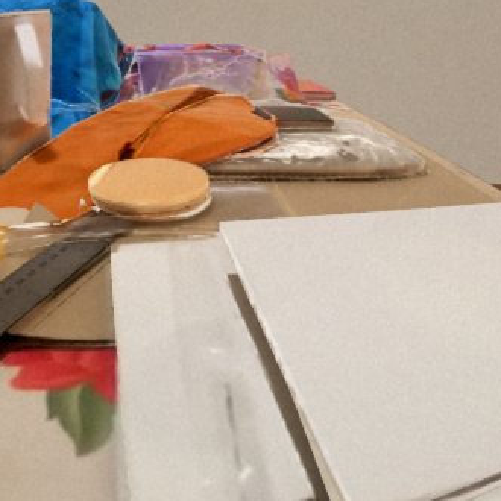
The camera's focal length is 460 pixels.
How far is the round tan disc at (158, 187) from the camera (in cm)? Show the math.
Physical size ≈ 8.8 cm
Edge pixels: (88, 187), (209, 187)
Size in pixels = 209 - 88 = 121 px
Depth = focal length * physical size / size in pixels = 460 * 8.8 / 121 = 33.5 cm
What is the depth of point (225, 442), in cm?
13.6
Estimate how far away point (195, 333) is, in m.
0.189
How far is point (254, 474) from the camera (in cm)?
12.4
